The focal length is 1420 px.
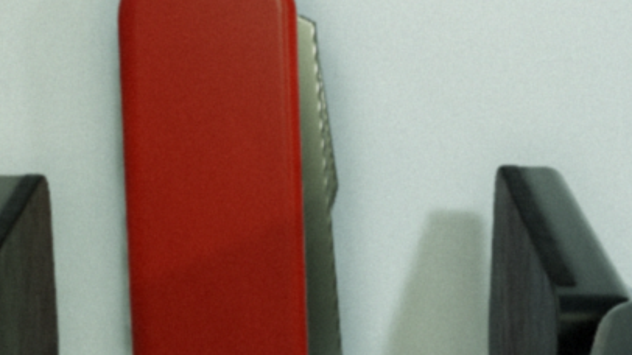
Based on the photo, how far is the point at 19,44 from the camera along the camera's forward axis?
0.164 metres

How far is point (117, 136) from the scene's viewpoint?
16.5 cm

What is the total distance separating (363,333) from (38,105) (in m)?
0.046

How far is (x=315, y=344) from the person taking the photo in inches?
6.11

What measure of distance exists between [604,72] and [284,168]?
0.042m

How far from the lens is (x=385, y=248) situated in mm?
166

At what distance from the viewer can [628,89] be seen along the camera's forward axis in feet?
0.545

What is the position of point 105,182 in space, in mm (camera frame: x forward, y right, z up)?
(165, -25, -1)

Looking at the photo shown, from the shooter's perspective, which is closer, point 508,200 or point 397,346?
point 508,200

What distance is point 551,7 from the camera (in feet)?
0.542

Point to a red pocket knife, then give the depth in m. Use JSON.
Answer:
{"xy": [254, 265], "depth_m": 0.150}

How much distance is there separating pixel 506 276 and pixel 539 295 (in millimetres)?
18

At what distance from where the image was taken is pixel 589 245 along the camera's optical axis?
0.379ft

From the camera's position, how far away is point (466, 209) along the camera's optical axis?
166 millimetres

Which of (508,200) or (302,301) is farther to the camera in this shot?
(302,301)

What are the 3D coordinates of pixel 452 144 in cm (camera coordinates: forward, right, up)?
(16.6, 1.6, 0.4)
